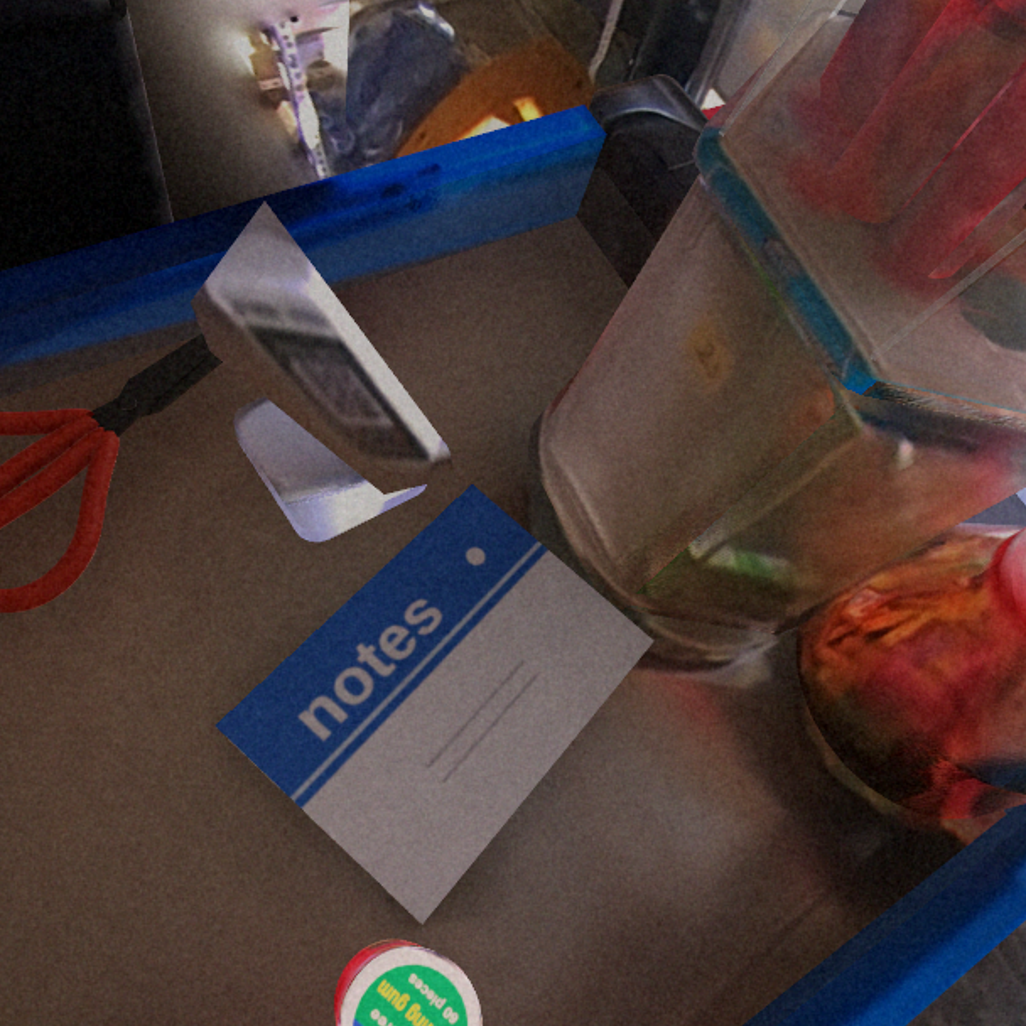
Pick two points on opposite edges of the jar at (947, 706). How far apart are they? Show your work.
Actual size ≈ 13.0 cm
Edge pixels: (891, 561), (988, 813)
Size in pixels = √((988 − 891)² + (813 − 561)²) = 270 px
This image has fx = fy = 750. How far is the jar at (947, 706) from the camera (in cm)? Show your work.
Distance from the camera = focal length × actual size / size in pixels = 750 × 13.0 / 270 = 36.1 cm
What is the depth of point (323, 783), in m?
0.358
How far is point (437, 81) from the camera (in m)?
1.313
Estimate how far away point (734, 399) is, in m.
0.313
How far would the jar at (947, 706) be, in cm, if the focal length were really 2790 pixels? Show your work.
Distance from the camera = focal length × actual size / size in pixels = 2790 × 13.0 / 270 = 134.3 cm
